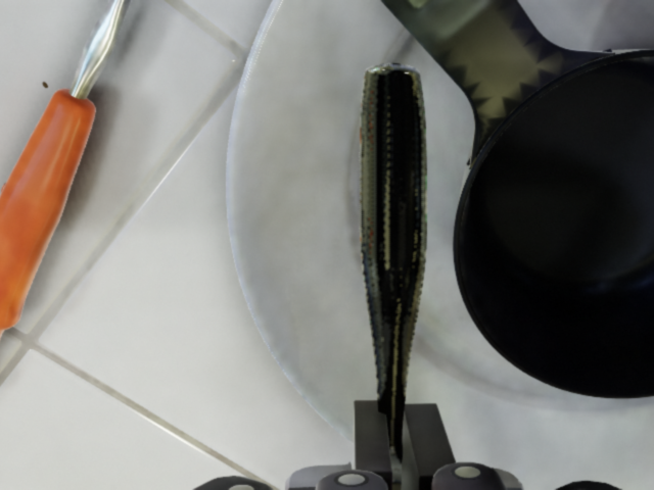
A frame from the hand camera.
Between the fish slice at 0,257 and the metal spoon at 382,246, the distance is 4.9 inches.
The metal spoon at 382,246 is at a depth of 7.0 inches.
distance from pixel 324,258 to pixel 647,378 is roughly 3.6 inches
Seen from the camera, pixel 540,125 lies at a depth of 9.8 inches.
